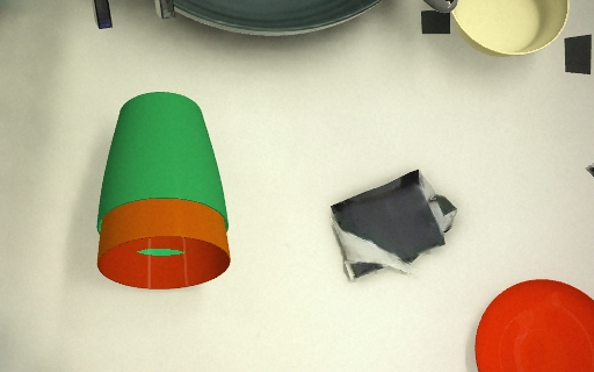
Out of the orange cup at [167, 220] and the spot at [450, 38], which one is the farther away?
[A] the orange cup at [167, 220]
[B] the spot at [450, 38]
B
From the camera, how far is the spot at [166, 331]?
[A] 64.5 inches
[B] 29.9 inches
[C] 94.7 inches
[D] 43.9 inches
B
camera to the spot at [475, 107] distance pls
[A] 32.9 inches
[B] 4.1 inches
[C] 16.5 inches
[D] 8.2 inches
A
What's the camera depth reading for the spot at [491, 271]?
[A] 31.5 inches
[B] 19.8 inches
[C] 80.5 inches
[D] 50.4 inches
A
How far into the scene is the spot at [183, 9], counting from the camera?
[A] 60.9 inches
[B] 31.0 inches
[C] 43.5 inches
B
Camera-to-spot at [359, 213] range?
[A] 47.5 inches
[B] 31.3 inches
B
